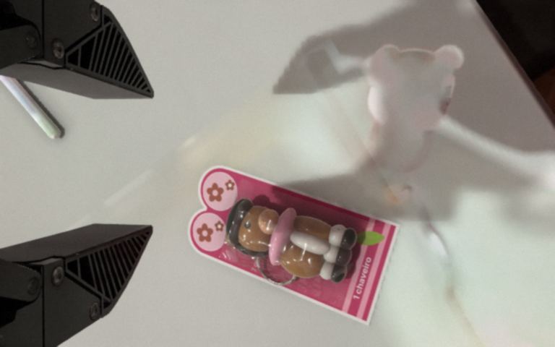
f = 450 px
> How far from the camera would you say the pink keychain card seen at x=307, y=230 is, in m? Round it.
Around 0.25 meters.
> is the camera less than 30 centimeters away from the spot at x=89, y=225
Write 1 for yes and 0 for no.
1
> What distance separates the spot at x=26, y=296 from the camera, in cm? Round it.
Roughly 11 centimeters.
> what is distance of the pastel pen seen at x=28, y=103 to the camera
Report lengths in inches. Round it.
Somewhere near 14 inches.
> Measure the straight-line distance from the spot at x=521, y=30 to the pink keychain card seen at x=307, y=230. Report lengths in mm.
That's roughly 857 millimeters.
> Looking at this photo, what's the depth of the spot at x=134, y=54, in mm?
Maybe 172 millimeters.
